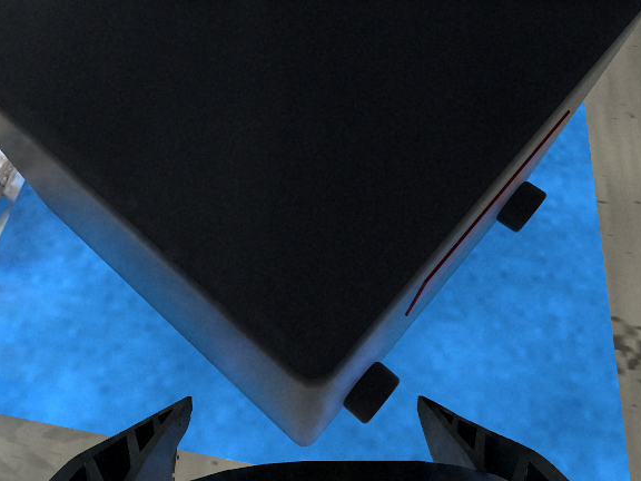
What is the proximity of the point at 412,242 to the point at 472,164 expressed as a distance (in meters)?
0.03

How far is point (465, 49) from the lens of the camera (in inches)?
6.20

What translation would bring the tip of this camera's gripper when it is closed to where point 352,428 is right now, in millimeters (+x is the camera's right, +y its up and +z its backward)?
(19, -37, -84)

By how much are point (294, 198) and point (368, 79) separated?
46 mm

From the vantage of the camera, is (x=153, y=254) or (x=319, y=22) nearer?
(x=153, y=254)

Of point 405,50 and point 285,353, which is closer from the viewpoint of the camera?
point 285,353

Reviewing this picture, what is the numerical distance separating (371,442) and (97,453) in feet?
0.48

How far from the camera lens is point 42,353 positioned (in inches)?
9.53

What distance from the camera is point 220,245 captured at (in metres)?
0.12

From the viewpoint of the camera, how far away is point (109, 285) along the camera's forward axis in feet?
0.85

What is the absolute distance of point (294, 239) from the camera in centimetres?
12.6

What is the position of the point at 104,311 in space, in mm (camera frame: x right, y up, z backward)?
(-107, -35, -253)

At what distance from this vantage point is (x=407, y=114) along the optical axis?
145 mm

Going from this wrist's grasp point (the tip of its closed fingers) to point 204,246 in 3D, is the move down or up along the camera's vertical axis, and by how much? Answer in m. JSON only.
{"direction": "up", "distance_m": 0.045}

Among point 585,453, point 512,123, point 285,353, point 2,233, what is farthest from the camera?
point 2,233

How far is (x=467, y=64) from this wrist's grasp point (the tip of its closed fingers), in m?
0.11

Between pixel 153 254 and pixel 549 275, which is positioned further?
pixel 549 275

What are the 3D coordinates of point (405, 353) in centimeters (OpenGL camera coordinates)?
(4.1, -5.4, -25.0)

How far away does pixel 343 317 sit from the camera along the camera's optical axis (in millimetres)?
117

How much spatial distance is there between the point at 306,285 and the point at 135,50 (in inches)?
3.55

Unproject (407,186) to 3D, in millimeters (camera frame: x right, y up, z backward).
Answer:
(22, 14, -134)

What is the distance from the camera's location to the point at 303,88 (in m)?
0.15

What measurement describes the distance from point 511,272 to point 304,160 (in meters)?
0.17

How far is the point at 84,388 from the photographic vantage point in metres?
0.24

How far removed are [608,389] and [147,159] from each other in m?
0.23

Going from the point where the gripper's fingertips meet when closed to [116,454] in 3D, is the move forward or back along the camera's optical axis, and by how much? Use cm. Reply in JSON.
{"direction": "back", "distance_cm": 3.1}

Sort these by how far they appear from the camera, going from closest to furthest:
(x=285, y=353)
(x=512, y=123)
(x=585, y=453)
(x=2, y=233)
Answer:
(x=285, y=353) → (x=512, y=123) → (x=585, y=453) → (x=2, y=233)
